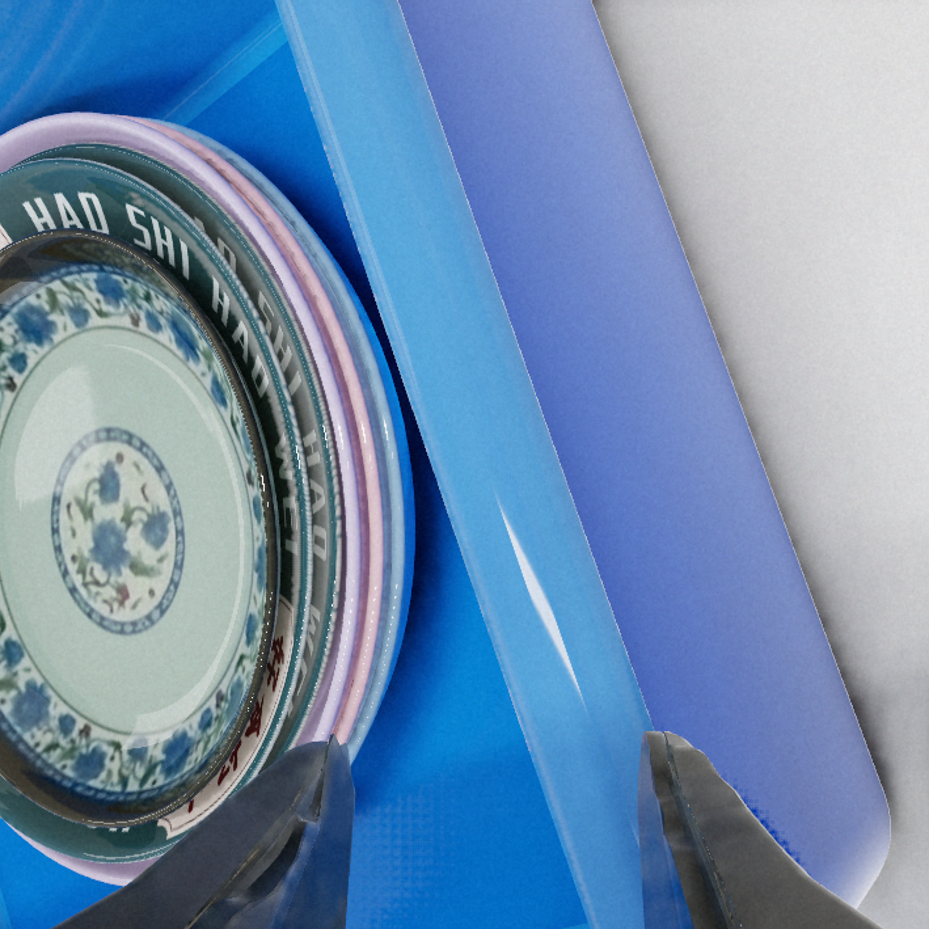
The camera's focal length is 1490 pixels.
The along-axis distance from the fingertips to the green patterned plate at 142,499 works out to 17.3 centimeters.
Compared with the fingertips, the light blue plate at 337,283 sits off to the side by 4.5 centimeters to the left.
Of pixel 768,50 and pixel 404,265, the one the claw is nearest to is pixel 404,265.
The left/right gap between the gripper fingers and the green patterned plate at 142,499 measures 10.0 centimeters to the left.
The photo places the light blue plate at 337,283 at a depth of 33.9 centimeters.
